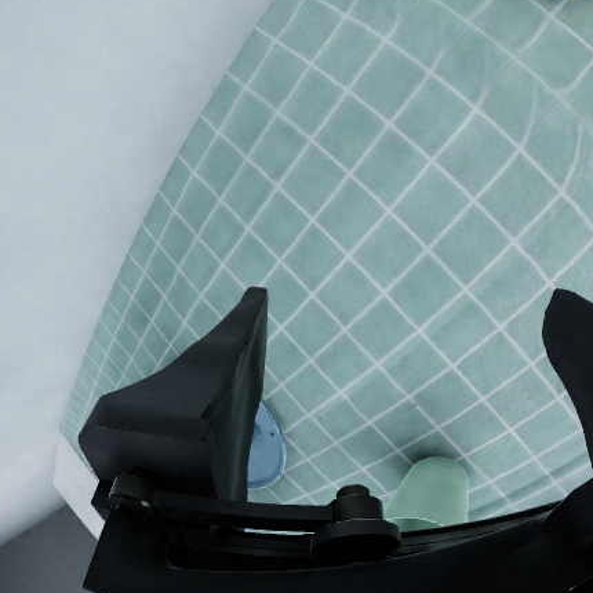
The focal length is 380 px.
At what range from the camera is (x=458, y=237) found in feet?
0.783

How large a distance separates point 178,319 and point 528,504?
0.403m

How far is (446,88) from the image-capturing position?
0.687 ft

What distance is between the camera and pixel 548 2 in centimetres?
15.3

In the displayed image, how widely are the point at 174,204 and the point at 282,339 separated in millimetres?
167

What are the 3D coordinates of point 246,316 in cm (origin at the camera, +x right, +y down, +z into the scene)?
(-1.3, 0.5, 9.4)

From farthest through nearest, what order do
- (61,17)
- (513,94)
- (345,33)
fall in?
(345,33)
(513,94)
(61,17)

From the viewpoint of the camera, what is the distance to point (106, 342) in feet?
1.625

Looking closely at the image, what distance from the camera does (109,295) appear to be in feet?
1.491

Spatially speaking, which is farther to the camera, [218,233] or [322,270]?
[218,233]

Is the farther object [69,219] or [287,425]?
[287,425]

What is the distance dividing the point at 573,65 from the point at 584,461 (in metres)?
0.297

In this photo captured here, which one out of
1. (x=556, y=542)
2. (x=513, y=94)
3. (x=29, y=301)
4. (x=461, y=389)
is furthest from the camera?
(x=29, y=301)

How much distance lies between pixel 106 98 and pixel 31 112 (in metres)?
0.058

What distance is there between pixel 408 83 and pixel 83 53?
0.703 ft

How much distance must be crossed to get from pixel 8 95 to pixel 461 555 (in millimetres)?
265

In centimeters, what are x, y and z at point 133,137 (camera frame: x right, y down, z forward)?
(-13.4, -12.9, 26.8)

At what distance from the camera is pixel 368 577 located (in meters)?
0.037

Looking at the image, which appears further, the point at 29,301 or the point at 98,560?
the point at 29,301

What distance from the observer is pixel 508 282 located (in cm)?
23.1

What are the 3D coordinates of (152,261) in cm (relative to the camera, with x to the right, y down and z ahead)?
(-15.8, -3.7, 39.1)

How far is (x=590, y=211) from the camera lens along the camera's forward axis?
0.188 metres

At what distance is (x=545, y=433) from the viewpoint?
245 mm
